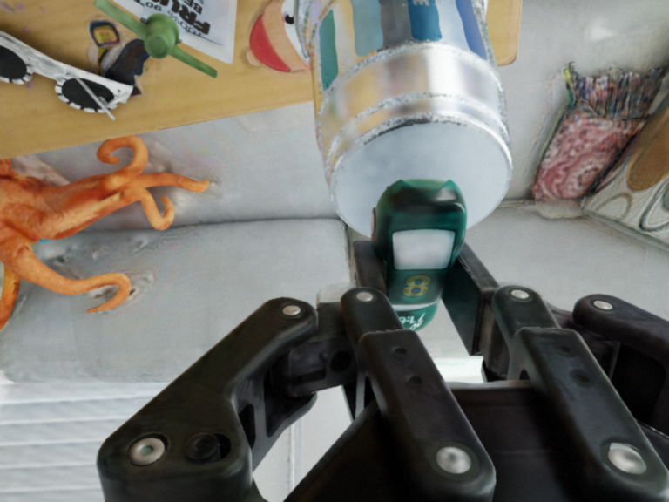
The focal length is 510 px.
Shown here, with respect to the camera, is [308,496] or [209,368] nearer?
[308,496]

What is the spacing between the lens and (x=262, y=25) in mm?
385

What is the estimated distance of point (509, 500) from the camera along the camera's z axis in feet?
0.246

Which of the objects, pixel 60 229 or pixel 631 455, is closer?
pixel 631 455

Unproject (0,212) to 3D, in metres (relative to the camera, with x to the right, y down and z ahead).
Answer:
(-0.699, -0.081, 1.068)

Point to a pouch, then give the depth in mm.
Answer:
[160, 30], 256 mm

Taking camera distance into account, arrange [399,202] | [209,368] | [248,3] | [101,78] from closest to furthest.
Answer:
1. [209,368]
2. [399,202]
3. [248,3]
4. [101,78]

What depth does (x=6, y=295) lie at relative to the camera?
118.8 cm

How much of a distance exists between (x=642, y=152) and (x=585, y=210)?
213mm

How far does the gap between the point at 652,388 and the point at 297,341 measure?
8.5 centimetres

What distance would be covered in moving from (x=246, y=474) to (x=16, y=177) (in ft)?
4.029

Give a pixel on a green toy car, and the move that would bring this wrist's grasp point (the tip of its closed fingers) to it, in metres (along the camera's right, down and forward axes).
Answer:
(416, 280), offset (0.000, 0.004, -0.020)

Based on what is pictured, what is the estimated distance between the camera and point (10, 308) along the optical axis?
120.1cm

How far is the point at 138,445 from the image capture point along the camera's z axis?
8.0cm

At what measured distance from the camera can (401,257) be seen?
0.149m

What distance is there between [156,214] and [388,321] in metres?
1.055

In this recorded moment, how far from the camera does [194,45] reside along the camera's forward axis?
0.917ft

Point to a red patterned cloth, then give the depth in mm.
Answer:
(578,172), 1192 mm

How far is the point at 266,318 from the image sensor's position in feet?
0.381

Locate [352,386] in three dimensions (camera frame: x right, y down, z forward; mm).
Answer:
(5, 34, 129)
